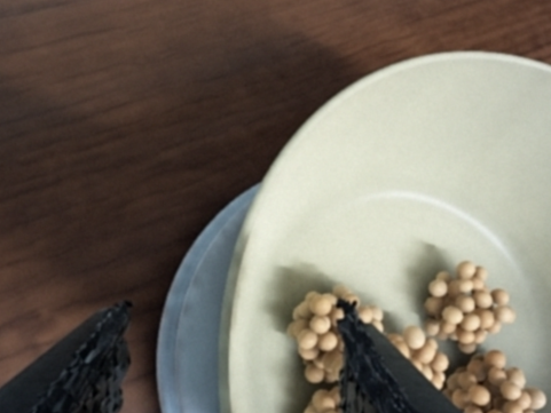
**what is distance of the surface at (78,366) to the camera
In m, please.**
0.062

**By how much does the camera's distance to the surface at (338,31) exceed its distance to the surface at (150,370) in m?**
0.066

**Which is the more faraway one, the surface at (68,323) or the surface at (60,346)?**
surface at (68,323)

**How much distance separates the camera from the surface at (424,108) in m?**
0.162

**What's the depth to the surface at (479,221) in m?**
0.205

